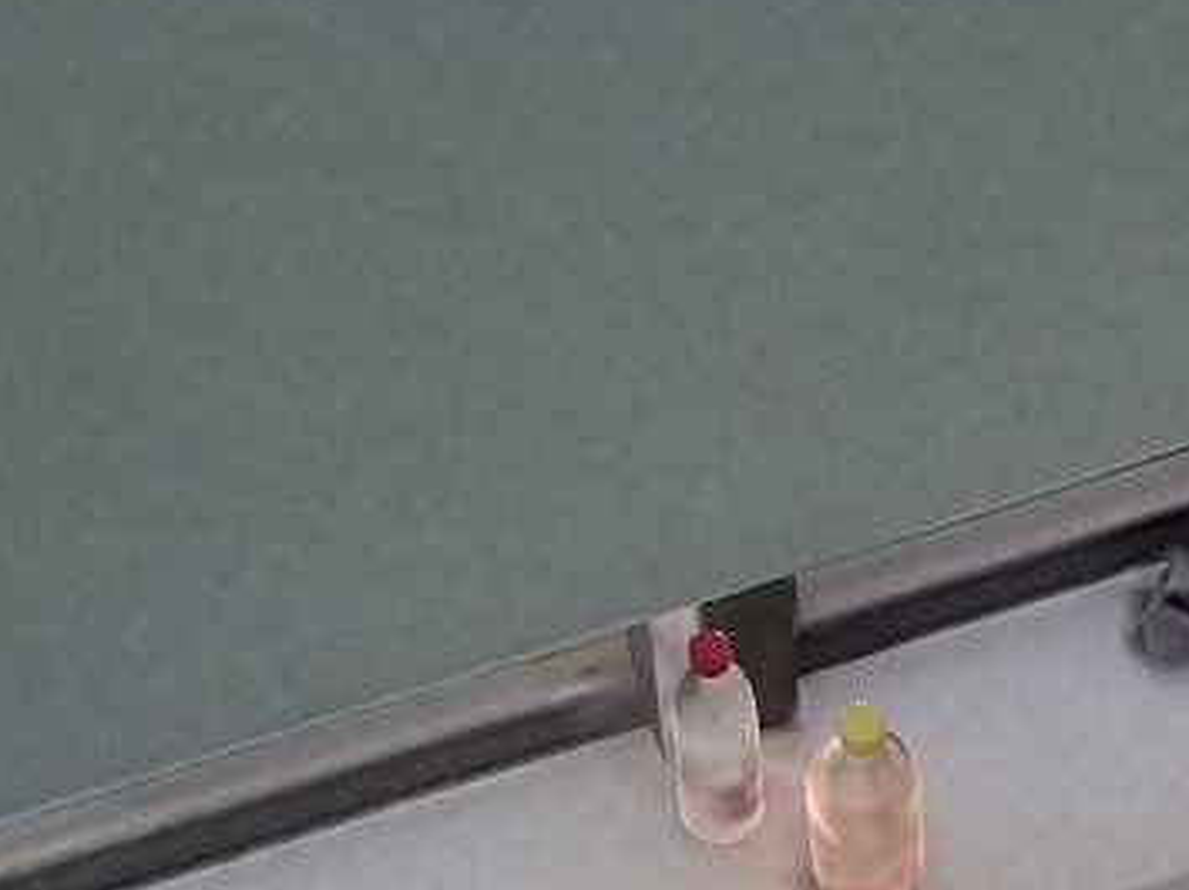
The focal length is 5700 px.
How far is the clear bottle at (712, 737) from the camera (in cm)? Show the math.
Real size ≈ 6.2 cm
Edges: (675, 740), (758, 734)
Size in pixels = √((758 - 675)² + (740 - 734)²) = 83 px
Distance from the camera = focal length × real size / size in pixels = 5700 × 6.2 / 83 = 425.8 cm
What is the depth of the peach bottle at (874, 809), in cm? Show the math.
Real size ≈ 8.8 cm
Edges: (806, 809), (923, 809)
Size in pixels = 923 - 806 = 117 px
Distance from the camera = focal length × real size / size in pixels = 5700 × 8.8 / 117 = 428.7 cm
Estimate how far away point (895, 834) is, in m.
4.253
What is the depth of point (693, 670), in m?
4.233
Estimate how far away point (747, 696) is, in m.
4.265
